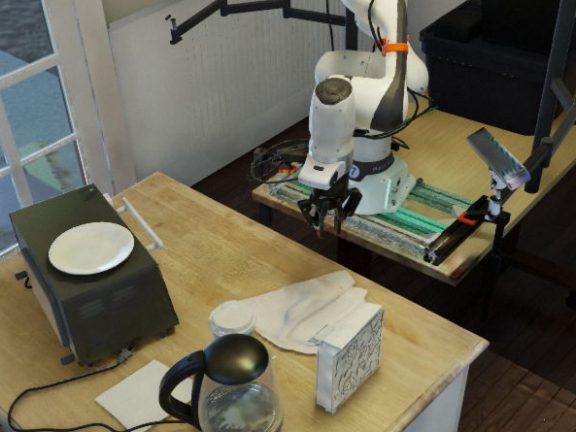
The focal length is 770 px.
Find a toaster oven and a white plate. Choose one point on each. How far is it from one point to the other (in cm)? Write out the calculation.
Toaster oven: at (84, 307), depth: about 149.0 cm
White plate: at (89, 244), depth: about 157.8 cm
Offset across the image: about 12.6 cm
Depth offset = 157.8 - 149.0 = 8.8 cm
Distance = sqrt(offset across the image^2 + depth offset^2) = sqrt(12.6^2 + 8.8^2) = 15.4 cm
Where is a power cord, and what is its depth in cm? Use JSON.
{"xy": [123, 356], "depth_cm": 159.4}
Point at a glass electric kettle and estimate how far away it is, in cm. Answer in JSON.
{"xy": [242, 372], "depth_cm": 125.8}
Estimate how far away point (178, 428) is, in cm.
145.2
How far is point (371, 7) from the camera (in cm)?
146.6
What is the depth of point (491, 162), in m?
1.303
